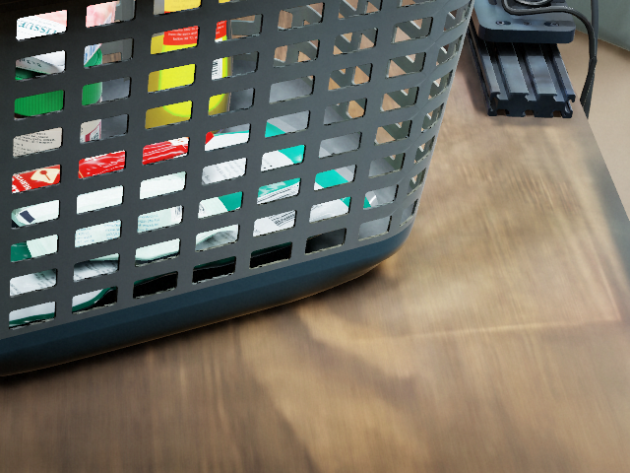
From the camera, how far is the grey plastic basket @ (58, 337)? From the look of it, the grey plastic basket @ (58, 337) is 105.3 cm from the camera.
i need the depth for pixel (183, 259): From the viewpoint of this photo, pixel (183, 259) is 106.4 cm away.
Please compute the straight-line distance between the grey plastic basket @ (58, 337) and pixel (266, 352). In the real scene, the grey plastic basket @ (58, 337) and pixel (266, 352) are separated by 12.6 cm, point to point.
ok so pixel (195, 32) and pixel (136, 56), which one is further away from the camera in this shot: Of pixel (195, 32) and pixel (136, 56), the one with the larger depth is pixel (195, 32).
